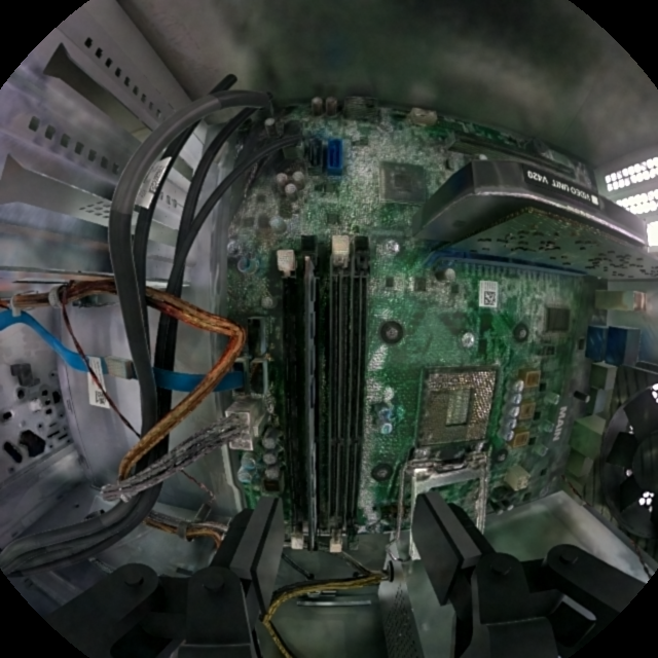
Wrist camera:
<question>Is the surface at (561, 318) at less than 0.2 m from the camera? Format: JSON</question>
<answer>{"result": true}</answer>
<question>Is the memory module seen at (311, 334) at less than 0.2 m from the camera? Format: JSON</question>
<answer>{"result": true}</answer>
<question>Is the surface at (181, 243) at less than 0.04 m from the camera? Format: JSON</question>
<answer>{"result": false}</answer>
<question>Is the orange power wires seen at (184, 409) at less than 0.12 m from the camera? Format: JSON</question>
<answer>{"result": true}</answer>
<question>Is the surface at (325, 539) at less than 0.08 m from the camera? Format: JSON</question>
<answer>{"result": false}</answer>
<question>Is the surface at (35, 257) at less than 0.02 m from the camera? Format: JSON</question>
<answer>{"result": false}</answer>
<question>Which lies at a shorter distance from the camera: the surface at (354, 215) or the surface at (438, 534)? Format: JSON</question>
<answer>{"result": "surface at (438, 534)"}</answer>
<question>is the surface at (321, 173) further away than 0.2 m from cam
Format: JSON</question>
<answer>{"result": false}</answer>
